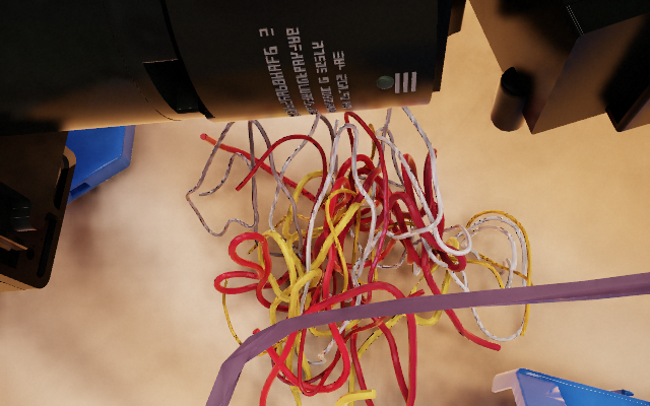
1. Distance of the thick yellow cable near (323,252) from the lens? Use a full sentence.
In this image, the depth of the thick yellow cable near (323,252) is roughly 20.2 centimeters.
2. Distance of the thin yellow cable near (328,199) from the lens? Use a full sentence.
In this image, the depth of the thin yellow cable near (328,199) is roughly 19.3 centimeters.
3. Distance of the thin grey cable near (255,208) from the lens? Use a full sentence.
In this image, the depth of the thin grey cable near (255,208) is roughly 22.6 centimeters.
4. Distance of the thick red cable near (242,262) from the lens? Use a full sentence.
In this image, the depth of the thick red cable near (242,262) is roughly 21.6 centimeters.
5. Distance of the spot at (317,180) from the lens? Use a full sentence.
In this image, the depth of the spot at (317,180) is roughly 27.2 centimeters.
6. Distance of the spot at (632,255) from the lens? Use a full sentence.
In this image, the depth of the spot at (632,255) is roughly 24.1 centimeters.
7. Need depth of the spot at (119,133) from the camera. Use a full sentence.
The spot at (119,133) lies at roughly 28.1 centimeters from the camera.
